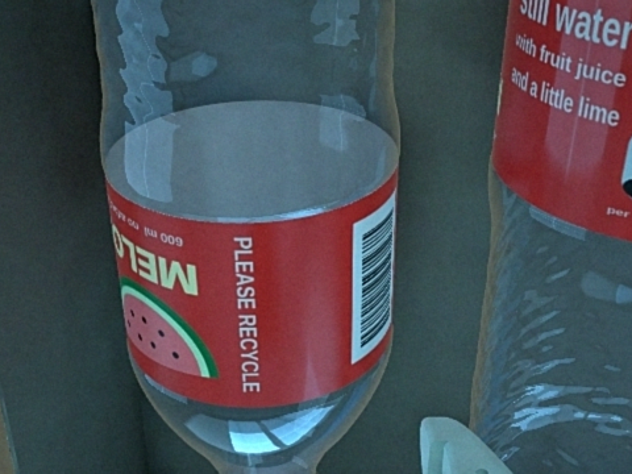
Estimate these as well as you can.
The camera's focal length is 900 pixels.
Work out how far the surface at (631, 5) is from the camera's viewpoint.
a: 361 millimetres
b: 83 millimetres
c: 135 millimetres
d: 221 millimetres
c
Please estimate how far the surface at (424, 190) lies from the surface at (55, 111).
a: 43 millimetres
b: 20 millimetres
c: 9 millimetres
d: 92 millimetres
d
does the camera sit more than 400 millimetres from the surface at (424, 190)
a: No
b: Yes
a
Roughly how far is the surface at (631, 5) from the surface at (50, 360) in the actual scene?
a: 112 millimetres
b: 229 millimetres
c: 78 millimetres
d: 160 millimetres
d
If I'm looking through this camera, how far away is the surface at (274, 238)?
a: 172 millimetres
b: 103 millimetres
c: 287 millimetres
a
